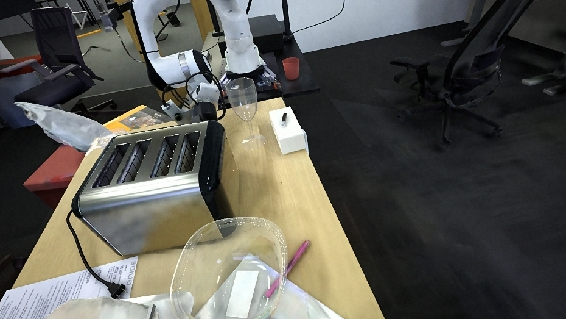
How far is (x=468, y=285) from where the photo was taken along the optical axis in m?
1.143

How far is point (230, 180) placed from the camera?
61.8 cm

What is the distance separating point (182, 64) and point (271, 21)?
115.4 centimetres

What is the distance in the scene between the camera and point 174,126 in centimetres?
64.4

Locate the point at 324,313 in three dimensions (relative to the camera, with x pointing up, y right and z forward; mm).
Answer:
(-271, 73, 464)

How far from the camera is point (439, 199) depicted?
1490mm

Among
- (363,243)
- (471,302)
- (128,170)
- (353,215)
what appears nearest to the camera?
(128,170)

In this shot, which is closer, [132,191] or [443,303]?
[132,191]

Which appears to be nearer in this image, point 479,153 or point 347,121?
point 479,153

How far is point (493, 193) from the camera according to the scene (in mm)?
1474

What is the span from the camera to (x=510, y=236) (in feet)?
4.196

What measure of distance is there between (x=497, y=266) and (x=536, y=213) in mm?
431

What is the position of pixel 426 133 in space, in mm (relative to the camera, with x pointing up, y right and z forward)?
(188, 1055, 1926)

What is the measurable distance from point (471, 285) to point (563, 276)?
0.390m

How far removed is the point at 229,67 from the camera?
47.19 inches

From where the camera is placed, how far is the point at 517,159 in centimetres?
163.6

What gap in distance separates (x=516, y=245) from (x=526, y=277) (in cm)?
16.0
